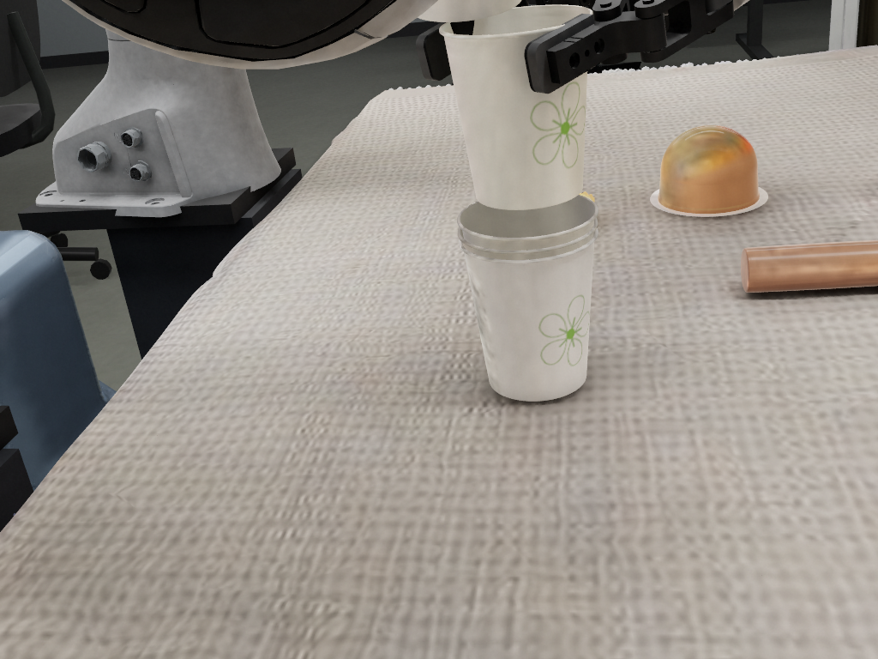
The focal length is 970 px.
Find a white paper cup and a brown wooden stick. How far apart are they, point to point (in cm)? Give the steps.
White paper cup: pixel (517, 293), depth ~ 46.8 cm
Brown wooden stick: pixel (854, 271), depth ~ 56.5 cm
Offset across the image ~ 20.6 cm
Depth offset = 56.5 - 46.8 = 9.7 cm
Straight-line distance = sqrt(offset across the image**2 + depth offset**2) = sqrt(20.6**2 + 9.7**2) = 22.8 cm
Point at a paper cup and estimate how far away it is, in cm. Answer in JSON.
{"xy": [556, 249], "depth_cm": 45.5}
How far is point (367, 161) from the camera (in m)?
0.948
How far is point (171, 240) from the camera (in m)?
0.860
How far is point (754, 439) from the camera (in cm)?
45.1
